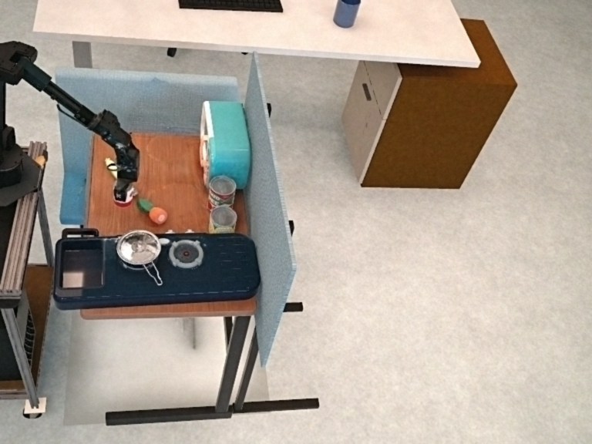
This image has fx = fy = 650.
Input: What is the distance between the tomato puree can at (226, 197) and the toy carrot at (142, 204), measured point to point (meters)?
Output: About 0.21 m, straight-line.
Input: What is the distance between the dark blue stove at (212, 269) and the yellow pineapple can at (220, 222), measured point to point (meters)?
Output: About 0.14 m, straight-line.
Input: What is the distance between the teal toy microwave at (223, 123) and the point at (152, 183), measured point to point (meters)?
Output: About 0.25 m, straight-line.
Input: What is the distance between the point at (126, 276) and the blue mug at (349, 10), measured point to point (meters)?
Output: About 1.27 m, straight-line.
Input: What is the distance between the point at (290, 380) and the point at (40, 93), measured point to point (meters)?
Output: About 1.67 m, straight-line.
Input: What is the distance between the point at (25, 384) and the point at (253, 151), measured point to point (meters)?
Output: About 0.90 m, straight-line.
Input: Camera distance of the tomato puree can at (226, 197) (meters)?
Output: 1.65 m, roughly.
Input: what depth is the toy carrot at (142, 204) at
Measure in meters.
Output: It's 1.66 m away.
